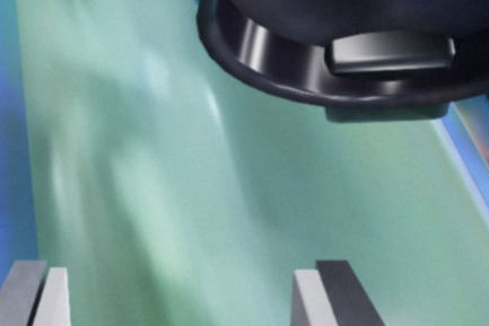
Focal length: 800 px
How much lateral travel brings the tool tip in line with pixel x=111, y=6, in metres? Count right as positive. -0.036
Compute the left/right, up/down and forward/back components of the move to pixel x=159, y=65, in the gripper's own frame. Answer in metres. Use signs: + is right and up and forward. [-0.008, -0.049, 0.344]
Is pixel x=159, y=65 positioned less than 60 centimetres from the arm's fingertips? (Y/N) Y
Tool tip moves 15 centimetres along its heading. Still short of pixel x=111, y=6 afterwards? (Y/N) Y
